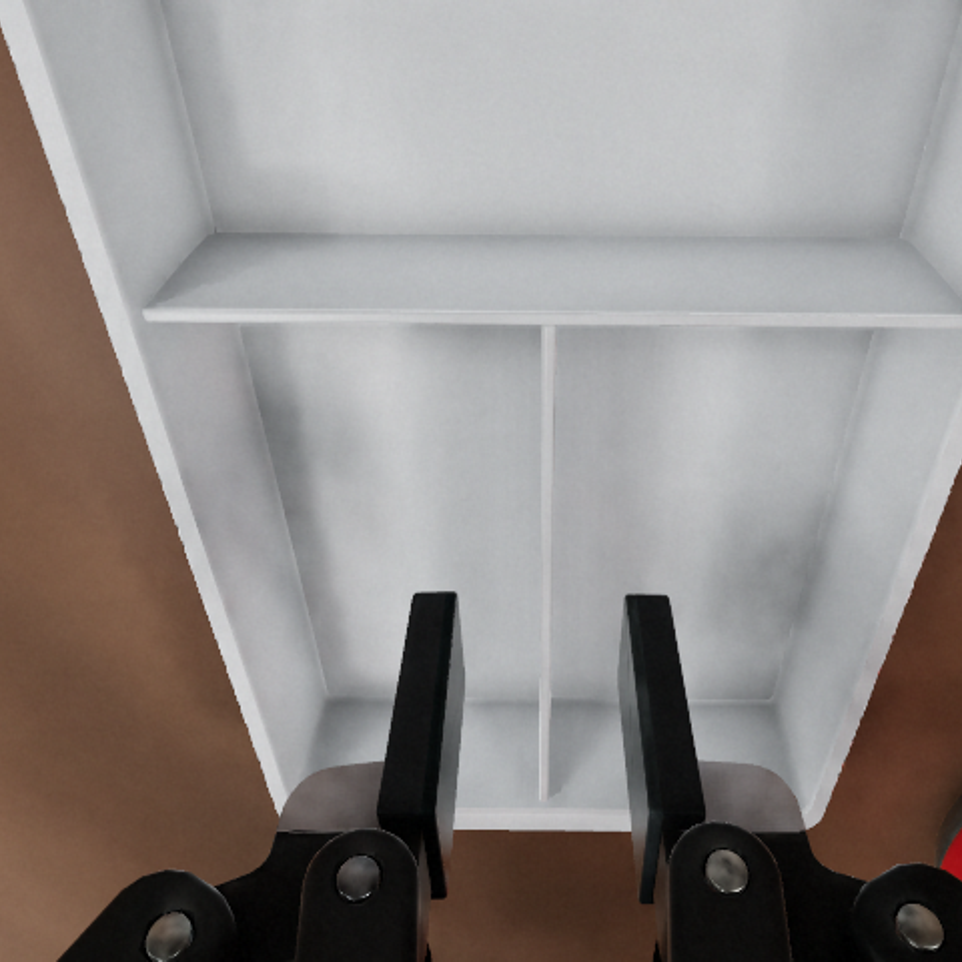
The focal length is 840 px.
1. How much reach is still needed along the approach axis to get level with the surface at (275, 574) in cm?
5.3 centimeters
2. Robot, is the surface at (37, 916) under 50 centimeters from your finger tips?
yes
3. Please report the distance between the fingertips and the surface at (333, 502). (in cm)
8.3 centimeters
4. How big is the sideways gap from the hand to the surface at (275, 574), and which way in cm?
left: 6.3 centimeters
